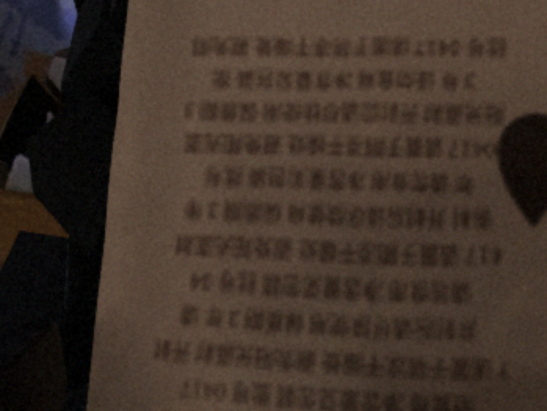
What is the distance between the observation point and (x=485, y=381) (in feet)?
0.37

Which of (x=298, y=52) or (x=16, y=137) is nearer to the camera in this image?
(x=298, y=52)

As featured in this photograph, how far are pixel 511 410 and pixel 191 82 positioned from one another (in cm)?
6.8

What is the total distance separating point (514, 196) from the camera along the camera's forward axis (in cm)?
11.7

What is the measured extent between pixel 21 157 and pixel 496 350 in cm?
153.5

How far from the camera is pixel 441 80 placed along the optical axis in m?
0.12

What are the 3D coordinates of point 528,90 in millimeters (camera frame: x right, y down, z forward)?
(37, -17, 119)

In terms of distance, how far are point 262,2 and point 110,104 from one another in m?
0.14

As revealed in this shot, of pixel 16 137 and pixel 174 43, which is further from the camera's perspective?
pixel 16 137

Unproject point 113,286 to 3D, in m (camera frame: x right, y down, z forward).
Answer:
(-0.025, 0.013, 0.129)

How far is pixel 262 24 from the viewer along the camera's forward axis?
0.13m

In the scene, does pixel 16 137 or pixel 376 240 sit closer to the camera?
pixel 376 240

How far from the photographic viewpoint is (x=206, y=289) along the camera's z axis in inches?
4.80

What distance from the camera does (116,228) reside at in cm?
13.2

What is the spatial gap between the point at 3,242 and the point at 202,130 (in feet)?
4.85

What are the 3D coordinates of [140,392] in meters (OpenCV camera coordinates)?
(-0.020, 0.028, 0.122)

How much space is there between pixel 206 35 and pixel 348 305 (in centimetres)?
4.8

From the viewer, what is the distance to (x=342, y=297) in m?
0.12

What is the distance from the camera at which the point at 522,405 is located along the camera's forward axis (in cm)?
11.1

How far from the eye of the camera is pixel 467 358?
0.11m

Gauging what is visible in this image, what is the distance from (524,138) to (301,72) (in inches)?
1.36
